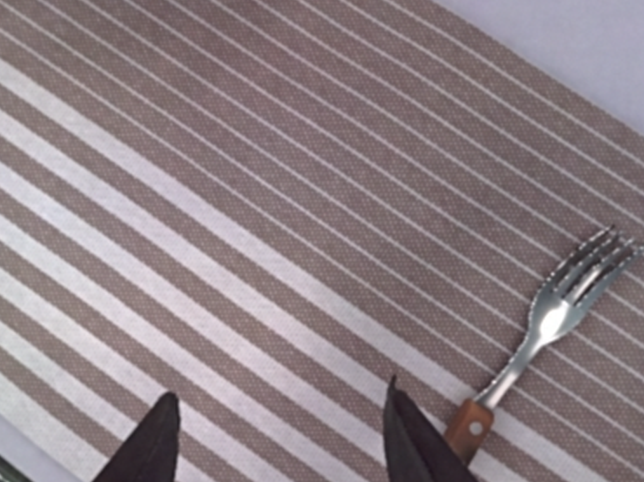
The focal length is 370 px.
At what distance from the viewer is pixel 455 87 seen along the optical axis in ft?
0.62

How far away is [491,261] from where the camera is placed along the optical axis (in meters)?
0.20

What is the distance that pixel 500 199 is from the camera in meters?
0.20

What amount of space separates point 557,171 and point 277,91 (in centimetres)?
14.7

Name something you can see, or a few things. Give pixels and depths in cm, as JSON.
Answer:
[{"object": "fork", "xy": [552, 308], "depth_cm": 19.9}]

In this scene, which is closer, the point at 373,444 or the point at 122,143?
the point at 122,143

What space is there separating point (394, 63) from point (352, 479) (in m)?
0.21

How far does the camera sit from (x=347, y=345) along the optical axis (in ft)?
0.65

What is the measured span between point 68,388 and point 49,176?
0.11 meters

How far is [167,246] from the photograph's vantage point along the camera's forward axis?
0.19 meters

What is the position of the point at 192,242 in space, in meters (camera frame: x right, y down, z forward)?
(-0.069, -0.001, 0.187)

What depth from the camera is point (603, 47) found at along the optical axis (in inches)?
7.69

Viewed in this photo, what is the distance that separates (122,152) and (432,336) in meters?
0.18

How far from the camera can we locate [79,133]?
0.18m

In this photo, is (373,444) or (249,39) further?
(373,444)

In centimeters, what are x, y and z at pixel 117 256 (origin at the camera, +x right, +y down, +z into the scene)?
(-10.8, 0.6, 18.4)

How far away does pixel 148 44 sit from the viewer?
6.92 inches
